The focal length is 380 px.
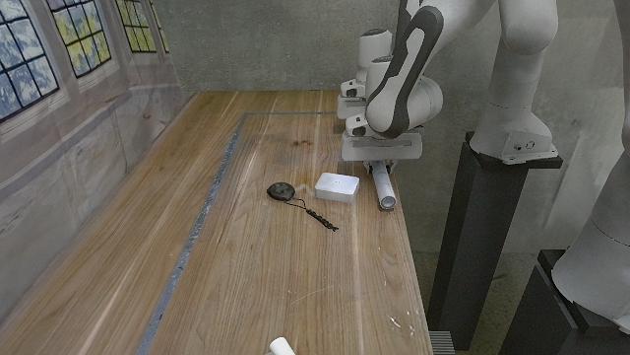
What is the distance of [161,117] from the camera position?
1277 mm

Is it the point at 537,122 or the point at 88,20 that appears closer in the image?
the point at 88,20

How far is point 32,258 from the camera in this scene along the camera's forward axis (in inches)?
29.29

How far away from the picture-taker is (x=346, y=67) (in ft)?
4.886

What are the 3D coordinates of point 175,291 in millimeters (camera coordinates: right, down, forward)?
(-261, 213, 716)

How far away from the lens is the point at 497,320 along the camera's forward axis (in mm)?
1628

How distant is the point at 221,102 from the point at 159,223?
71.2 cm

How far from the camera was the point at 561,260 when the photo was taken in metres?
0.685

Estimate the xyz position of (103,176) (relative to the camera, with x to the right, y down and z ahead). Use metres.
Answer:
(-0.527, -0.004, 0.953)

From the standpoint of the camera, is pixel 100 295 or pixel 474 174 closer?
pixel 100 295

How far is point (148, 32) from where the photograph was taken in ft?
3.918

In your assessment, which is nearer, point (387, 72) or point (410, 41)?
point (410, 41)

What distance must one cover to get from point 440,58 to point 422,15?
882 millimetres

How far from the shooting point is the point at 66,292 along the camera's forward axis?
2.367ft

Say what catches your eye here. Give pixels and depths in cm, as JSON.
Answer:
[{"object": "black stopwatch", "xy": [285, 188], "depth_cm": 94.5}, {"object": "white box", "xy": [325, 184], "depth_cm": 94.0}]

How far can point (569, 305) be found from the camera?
2.142ft

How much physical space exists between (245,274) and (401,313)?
0.300 metres

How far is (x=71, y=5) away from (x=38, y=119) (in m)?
0.282
